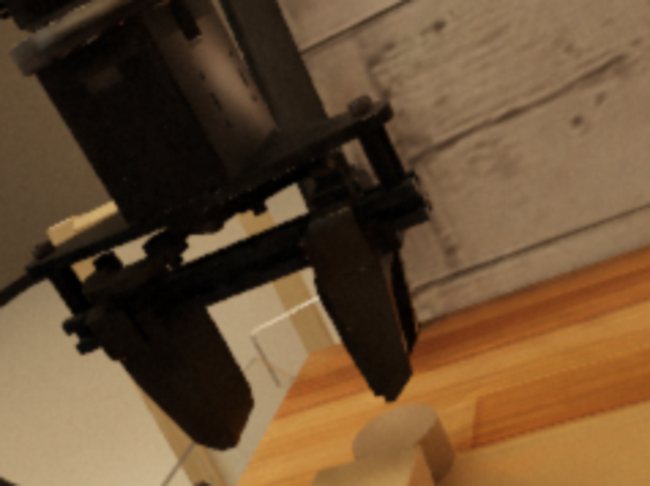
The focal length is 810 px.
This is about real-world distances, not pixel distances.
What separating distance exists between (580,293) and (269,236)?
15.2 cm

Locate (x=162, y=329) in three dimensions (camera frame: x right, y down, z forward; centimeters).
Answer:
(-4.0, 2.1, 19.8)

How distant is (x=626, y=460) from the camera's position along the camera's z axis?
19.9cm

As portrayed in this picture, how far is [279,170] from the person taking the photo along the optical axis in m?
0.178

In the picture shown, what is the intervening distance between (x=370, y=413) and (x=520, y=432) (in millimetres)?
68

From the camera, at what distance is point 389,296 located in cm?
18.2

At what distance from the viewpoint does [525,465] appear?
216 millimetres

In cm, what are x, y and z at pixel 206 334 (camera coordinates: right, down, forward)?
(-3.1, 2.4, 21.5)

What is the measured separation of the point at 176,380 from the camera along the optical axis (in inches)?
8.03

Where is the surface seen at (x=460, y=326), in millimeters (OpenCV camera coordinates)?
(53, 33, 322)

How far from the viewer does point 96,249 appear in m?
0.194

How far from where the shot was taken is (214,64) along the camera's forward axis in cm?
19.5

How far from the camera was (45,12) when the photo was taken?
167 millimetres

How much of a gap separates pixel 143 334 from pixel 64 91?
0.060 metres

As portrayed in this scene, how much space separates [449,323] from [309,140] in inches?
6.63

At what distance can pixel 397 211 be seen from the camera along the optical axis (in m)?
0.185
